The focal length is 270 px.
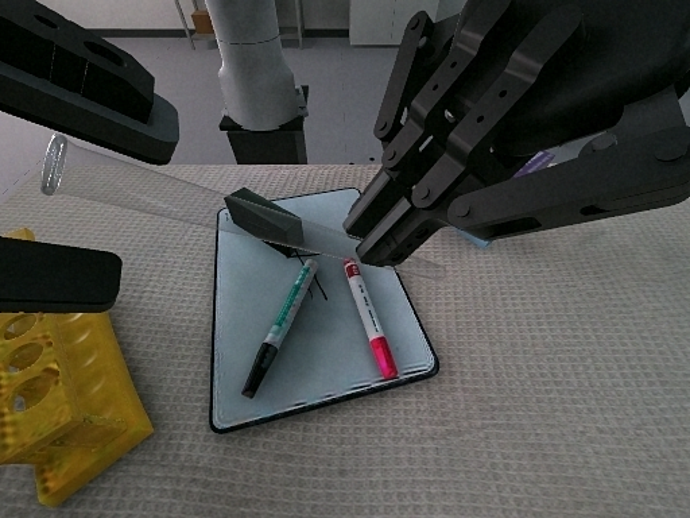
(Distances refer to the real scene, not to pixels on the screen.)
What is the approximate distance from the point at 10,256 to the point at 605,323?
462mm

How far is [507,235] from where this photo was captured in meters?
0.104

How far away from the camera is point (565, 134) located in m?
0.089

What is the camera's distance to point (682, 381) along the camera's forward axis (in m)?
0.271

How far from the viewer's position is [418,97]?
113 millimetres

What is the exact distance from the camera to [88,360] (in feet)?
0.877

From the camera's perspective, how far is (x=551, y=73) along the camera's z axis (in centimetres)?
8.1

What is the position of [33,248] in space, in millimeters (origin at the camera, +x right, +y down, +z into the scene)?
(-98, -3, 85)

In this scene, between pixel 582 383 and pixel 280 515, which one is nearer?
pixel 280 515

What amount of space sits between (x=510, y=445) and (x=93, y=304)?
12.19 inches

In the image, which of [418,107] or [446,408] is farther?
[446,408]

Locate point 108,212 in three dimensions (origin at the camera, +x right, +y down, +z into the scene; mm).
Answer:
(-360, -71, 414)

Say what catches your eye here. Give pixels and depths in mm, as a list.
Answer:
- clear thin tube (111, 184): 73 mm

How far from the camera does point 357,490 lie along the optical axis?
0.720 ft

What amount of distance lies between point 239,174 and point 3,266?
431 mm

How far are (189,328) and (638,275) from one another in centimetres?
55.4

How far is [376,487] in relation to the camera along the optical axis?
0.724 feet

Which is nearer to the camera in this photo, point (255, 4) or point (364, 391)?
point (364, 391)
